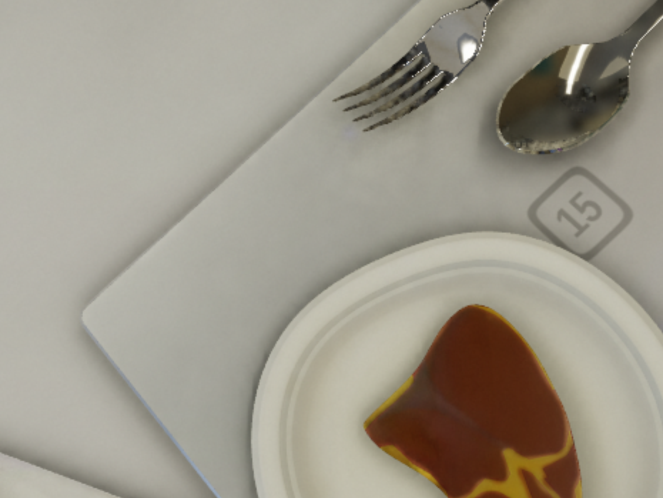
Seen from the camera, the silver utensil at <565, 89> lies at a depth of 39 centimetres.
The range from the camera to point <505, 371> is 36 centimetres.
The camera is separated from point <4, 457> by 41 centimetres.
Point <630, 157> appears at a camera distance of 39 centimetres.
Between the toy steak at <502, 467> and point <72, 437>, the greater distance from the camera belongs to point <72, 437>.
